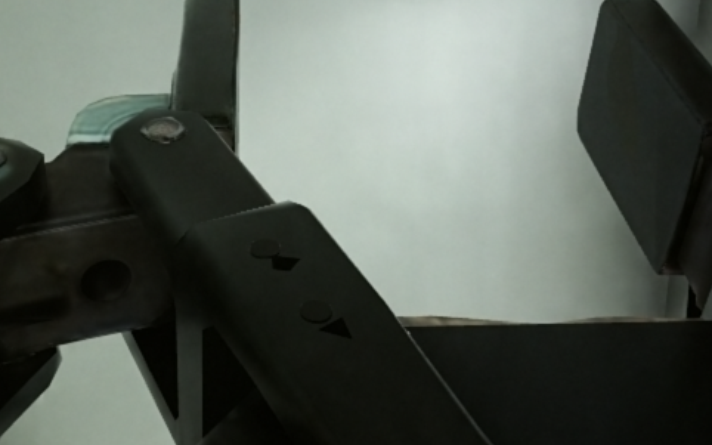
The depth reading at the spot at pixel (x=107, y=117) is 12.6 centimetres.
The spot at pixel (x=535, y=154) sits 30.2 centimetres from the camera.
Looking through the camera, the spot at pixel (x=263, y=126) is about 28.9 centimetres away.
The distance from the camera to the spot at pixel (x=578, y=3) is 28.1 centimetres.
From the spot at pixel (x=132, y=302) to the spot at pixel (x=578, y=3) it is 19.4 centimetres.
